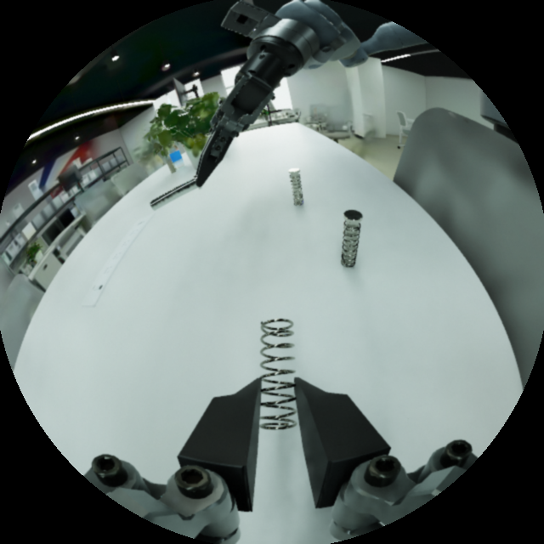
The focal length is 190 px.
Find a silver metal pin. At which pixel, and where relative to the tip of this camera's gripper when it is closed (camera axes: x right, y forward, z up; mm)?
(158, 202), offset (-121, 88, 123)

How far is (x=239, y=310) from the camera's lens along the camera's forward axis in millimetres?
179

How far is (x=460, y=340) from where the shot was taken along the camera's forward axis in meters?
0.10

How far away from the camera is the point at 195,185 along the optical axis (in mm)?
176

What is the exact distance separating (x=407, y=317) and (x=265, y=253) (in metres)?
0.17

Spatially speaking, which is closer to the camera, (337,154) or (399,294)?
(399,294)

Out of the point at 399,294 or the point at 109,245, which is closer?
the point at 399,294

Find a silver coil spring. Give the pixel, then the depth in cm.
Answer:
[269,403], 6.2 cm

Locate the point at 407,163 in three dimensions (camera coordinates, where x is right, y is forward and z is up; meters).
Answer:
(0.261, 0.262, 0.209)

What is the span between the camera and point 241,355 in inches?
5.81

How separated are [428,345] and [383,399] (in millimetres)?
61

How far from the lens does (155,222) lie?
1.255 ft

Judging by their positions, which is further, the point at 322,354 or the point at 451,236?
the point at 451,236

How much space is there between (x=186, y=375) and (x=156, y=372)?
37 mm

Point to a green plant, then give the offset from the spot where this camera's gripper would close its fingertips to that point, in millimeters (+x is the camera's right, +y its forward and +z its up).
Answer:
(197,138), offset (-284, 485, 557)

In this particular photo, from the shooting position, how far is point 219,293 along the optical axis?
0.20 meters

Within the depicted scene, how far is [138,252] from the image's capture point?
0.30 metres

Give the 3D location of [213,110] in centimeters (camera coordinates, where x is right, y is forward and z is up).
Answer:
(-22.4, 52.8, 62.4)

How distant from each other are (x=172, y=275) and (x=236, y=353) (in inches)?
5.84

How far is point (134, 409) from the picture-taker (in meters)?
0.12
